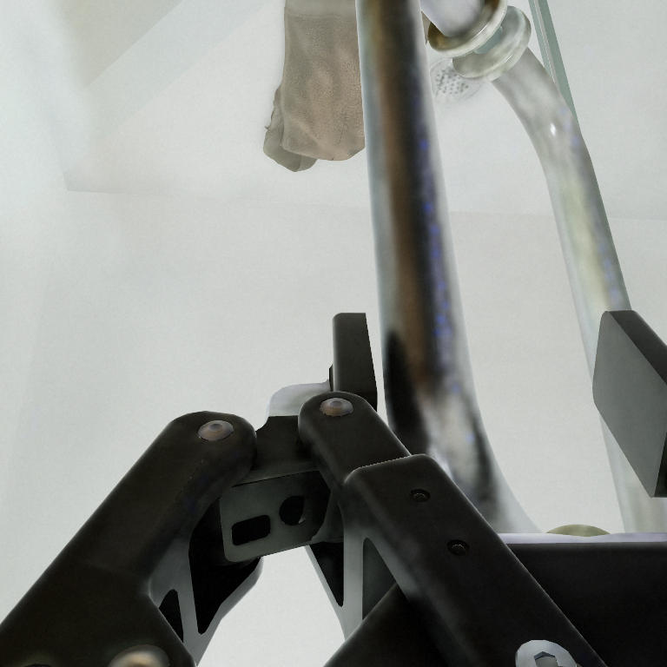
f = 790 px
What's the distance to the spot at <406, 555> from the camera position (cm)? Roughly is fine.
About 9cm
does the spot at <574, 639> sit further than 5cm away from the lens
Yes
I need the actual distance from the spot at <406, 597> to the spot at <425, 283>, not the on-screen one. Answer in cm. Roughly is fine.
About 9cm
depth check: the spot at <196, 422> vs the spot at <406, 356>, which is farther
The spot at <406, 356>
